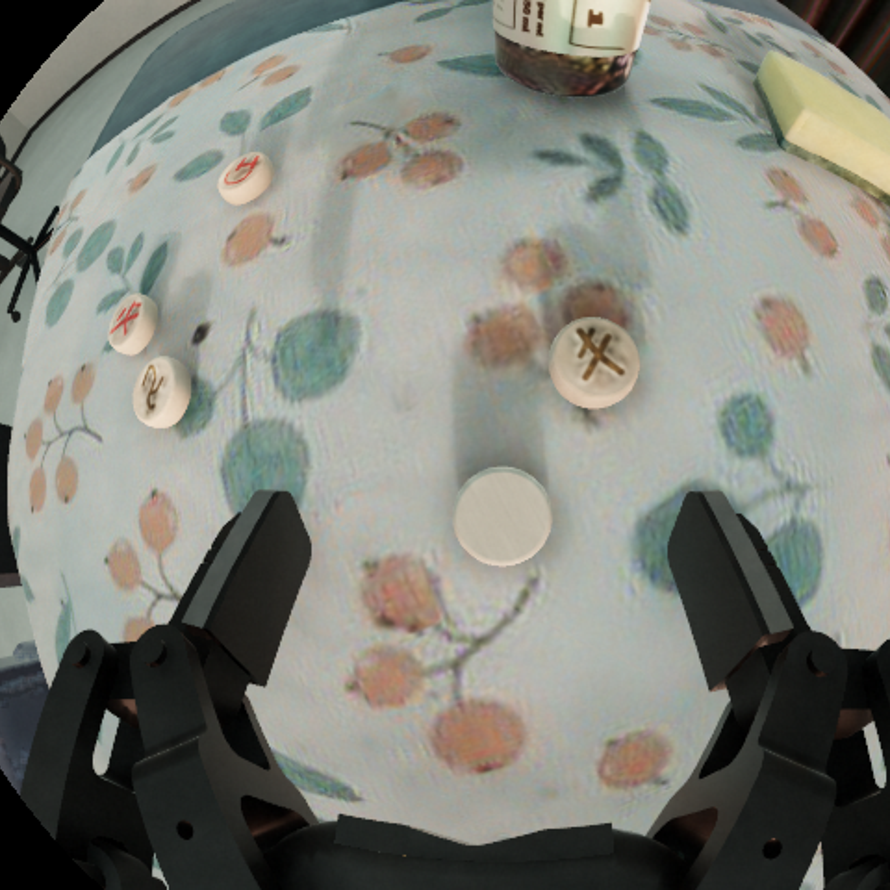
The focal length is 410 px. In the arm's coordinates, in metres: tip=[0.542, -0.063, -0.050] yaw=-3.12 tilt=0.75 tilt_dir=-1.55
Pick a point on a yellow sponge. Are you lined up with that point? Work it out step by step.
Yellow sponge: pixel (781, 88)
Spot straight below the gripper: (487, 506)
Error right in the picture ≈ 0.144 m
Error up in the picture ≈ 0.193 m
Picture right, in the arm's axes = (cos(yaw), sin(yaw)) = (cos(-3.12), sin(-3.12)) = (-1.000, -0.022)
Picture up, in the arm's axes = (-sin(yaw), cos(yaw)) = (0.022, -1.000)
Move = error right · picture right + error up · picture up = 0.144 · (-1.000, -0.022) + 0.193 · (0.022, -1.000) = (-0.140, -0.196) m
New position = tip + move = (0.542, -0.063) + (-0.140, -0.196) = (0.402, -0.259) m
Distance to move = √((-0.140)² + (-0.196)²) = 0.241 m
Lined up (within 0.02 m)? 0.241 ≥ 0.02, so no
